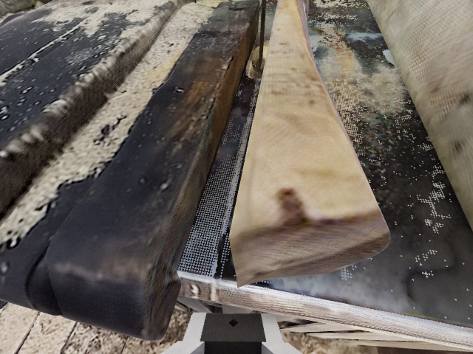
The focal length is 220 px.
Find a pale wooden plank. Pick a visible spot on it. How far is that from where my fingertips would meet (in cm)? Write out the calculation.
Where the fingertips would meet: pixel (233, 330), depth: about 8.0 cm
Pale wooden plank: pixel (306, 197), depth: about 9.0 cm
Ahead = object depth - fingertip depth = 9.0 - 8.0 = 1.0 cm
Right of the fingertips: about 3.0 cm
Down from the fingertips: about -4.8 cm
Total distance = sqrt(ahead^2 + right^2 + down^2) = sqrt(1.0^2 + 3.0^2 + (-4.8)^2) = 5.7 cm
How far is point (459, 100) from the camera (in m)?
0.219
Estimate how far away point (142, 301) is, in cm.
13.9
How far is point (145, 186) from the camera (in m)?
0.174
